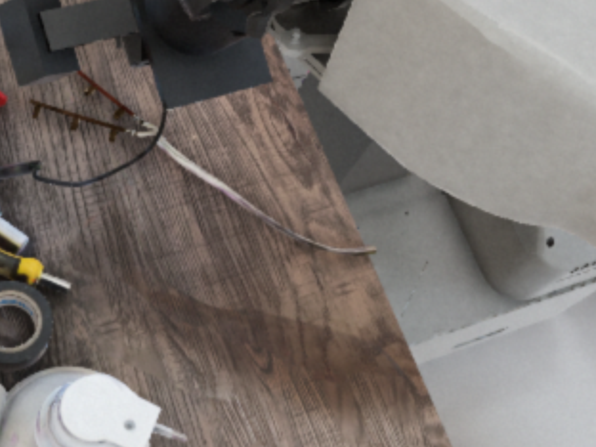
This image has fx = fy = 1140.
Q: Estimate depth: the pale wire at (182, 159). A rough figure will do. Tell me briefly.
A: The distance from the camera to the pale wire at (182, 159) is 29 inches.
Q: Find which of pixel (37, 318) and pixel (390, 293) lies farther from the camera. Tell me briefly.
A: Given pixel (37, 318) and pixel (390, 293), the farther one from the lens is pixel (390, 293).
Q: Length of the straight line joining the pale wire at (182, 159) and pixel (390, 293)? A rough figure will do. Tell me briefly.
A: Taking depth into account, the pale wire at (182, 159) and pixel (390, 293) are 24 inches apart.
Q: distance pixel (524, 18) and pixel (522, 218)
A rough figure will do. Tell me briefly.
A: A straight line from pixel (524, 18) to pixel (522, 218) would be 4 inches long.
Q: how far away is pixel (37, 318) from pixel (325, 39)
A rough figure will do. Tell me briefly.
A: A straight line from pixel (325, 39) to pixel (37, 318) would be 10 inches long.
Q: Tell which is farther away: pixel (312, 444) or pixel (325, 39). Tell me briefly.
A: Comparing pixel (325, 39) and pixel (312, 444), the more distant object is pixel (312, 444).
